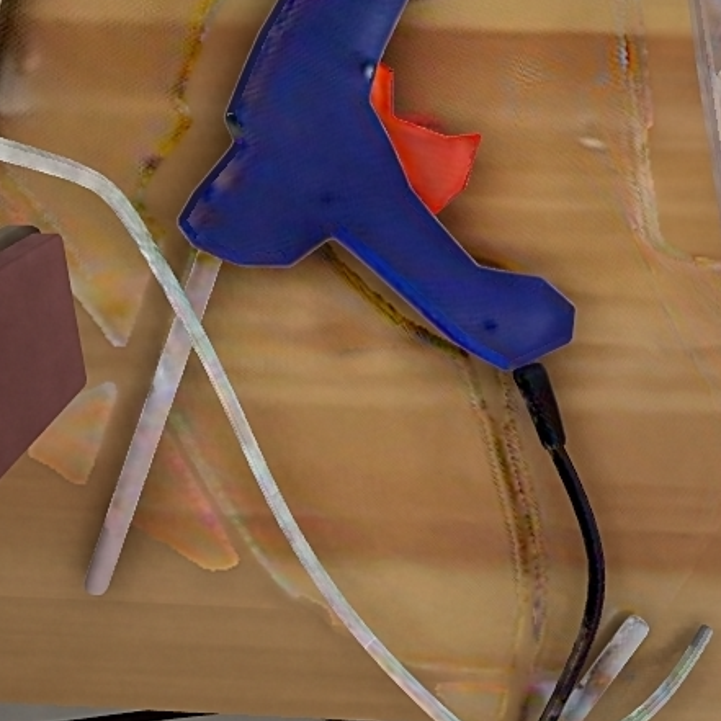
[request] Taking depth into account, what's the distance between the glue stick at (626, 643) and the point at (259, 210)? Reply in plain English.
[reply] My estimate is 6.4 inches.
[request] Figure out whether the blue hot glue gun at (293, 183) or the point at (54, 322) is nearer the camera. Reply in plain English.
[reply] The point at (54, 322) is closer to the camera.
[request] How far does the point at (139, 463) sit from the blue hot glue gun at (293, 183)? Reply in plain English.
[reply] Estimated: 3.5 inches.
